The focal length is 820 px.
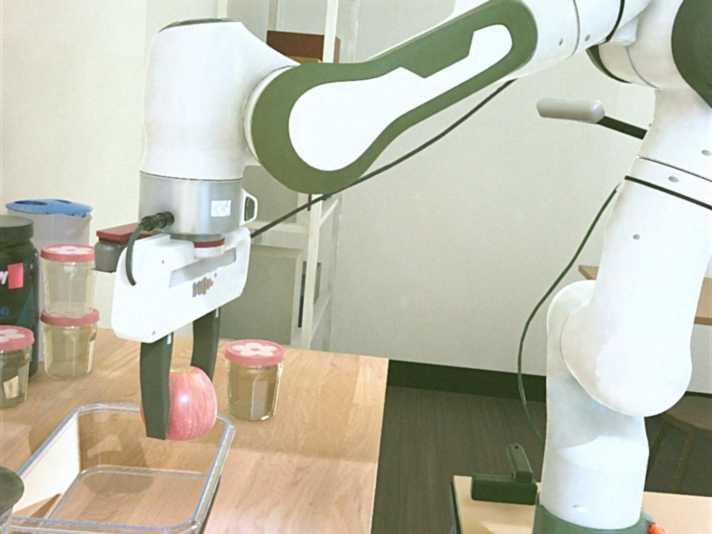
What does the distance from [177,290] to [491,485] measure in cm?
74.1

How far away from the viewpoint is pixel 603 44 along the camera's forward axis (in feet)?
2.746

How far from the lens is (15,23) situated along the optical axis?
1.322m

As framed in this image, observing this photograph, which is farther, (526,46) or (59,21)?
(59,21)

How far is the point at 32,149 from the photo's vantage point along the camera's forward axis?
1425 mm

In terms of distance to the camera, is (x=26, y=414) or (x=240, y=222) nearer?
(x=240, y=222)

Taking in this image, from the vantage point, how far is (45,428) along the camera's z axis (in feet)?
3.443

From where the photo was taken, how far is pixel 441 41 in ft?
2.116

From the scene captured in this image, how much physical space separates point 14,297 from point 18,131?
0.352 m

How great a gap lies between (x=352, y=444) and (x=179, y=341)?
1.609ft

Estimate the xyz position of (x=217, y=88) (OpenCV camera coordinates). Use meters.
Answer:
(-0.113, -0.146, 0.669)

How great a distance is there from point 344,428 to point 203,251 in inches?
19.89

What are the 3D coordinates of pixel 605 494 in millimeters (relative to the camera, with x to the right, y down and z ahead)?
(265, 241, 870)

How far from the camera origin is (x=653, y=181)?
828 mm

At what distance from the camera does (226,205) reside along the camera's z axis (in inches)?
27.46

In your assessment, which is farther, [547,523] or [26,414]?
[26,414]

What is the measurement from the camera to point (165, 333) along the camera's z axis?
26.32 inches
